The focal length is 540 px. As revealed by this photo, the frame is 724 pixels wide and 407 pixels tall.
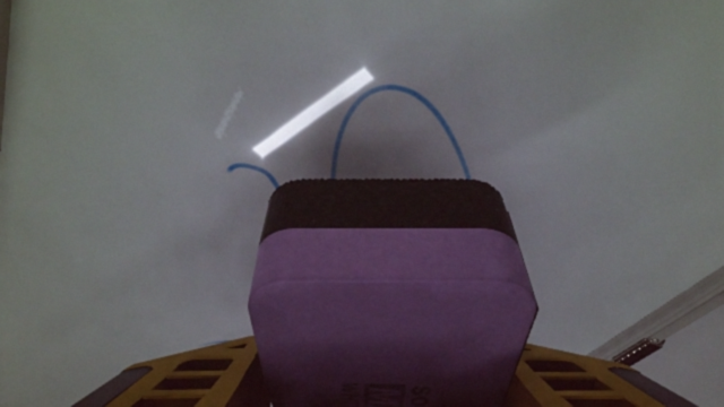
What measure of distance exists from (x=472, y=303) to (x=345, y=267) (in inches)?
0.86

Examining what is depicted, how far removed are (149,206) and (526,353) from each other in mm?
121

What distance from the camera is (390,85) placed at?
0.465ft

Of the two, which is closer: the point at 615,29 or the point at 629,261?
the point at 615,29

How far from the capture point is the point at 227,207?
0.173m

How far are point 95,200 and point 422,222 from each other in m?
0.120

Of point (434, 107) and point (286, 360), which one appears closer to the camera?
point (286, 360)

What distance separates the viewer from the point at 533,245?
0.185 m

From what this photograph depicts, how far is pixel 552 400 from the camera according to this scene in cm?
9.2

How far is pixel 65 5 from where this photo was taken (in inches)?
5.00

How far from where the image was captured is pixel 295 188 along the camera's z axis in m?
0.105

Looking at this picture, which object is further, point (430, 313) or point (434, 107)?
point (434, 107)

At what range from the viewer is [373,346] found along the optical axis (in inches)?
3.90

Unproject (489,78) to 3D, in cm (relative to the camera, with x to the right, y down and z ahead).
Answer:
(3.3, -3.2, 14.0)

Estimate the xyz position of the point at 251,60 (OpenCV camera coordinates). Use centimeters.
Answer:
(-2.8, -3.6, 13.7)

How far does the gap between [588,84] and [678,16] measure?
24mm

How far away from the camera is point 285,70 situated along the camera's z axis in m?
0.139
